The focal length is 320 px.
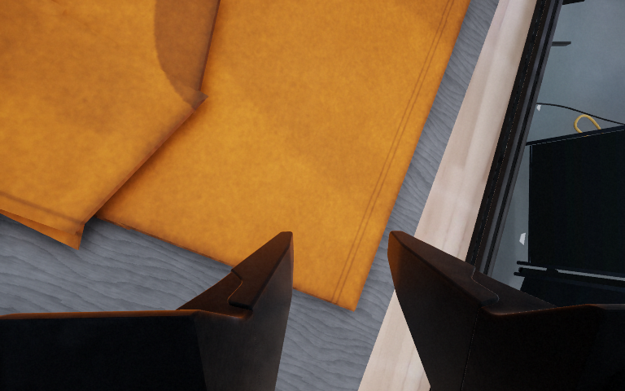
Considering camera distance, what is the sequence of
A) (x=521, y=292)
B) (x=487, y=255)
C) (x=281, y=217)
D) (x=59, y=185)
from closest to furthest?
(x=521, y=292)
(x=59, y=185)
(x=281, y=217)
(x=487, y=255)

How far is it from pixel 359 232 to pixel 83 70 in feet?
0.524

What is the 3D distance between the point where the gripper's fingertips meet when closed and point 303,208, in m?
0.073

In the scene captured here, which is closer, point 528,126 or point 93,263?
point 93,263

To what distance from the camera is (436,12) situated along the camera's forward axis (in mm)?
226

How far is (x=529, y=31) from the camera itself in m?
0.388

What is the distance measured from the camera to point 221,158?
0.545ft

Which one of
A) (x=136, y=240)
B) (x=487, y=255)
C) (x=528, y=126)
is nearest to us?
(x=136, y=240)

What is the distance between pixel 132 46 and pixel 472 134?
328 millimetres

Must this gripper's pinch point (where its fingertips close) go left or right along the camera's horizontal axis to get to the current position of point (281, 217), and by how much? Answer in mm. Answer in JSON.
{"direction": "left", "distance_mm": 27}

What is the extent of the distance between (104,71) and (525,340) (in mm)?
171

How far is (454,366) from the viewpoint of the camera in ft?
0.228

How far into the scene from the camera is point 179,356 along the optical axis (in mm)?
39

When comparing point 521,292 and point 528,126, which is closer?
point 521,292

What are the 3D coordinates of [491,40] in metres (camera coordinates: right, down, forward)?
(0.205, -0.177, 0.365)

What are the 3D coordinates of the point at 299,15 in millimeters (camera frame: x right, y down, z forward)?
(-7, -104, 185)

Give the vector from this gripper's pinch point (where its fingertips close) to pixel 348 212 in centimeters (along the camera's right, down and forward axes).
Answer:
(1.2, -0.9, 8.2)

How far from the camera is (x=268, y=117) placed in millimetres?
176

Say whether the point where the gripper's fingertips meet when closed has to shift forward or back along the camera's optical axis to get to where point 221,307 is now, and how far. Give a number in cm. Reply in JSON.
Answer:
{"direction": "back", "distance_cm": 5.2}

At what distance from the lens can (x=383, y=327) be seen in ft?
0.982

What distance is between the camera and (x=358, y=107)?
199 mm

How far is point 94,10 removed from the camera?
0.140 m

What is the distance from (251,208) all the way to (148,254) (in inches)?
2.15

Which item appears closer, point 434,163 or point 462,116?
point 434,163

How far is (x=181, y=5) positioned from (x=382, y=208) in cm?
15.6

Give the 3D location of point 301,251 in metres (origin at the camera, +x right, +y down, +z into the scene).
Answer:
(-0.006, 0.032, 0.182)

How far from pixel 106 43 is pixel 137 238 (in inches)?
3.49
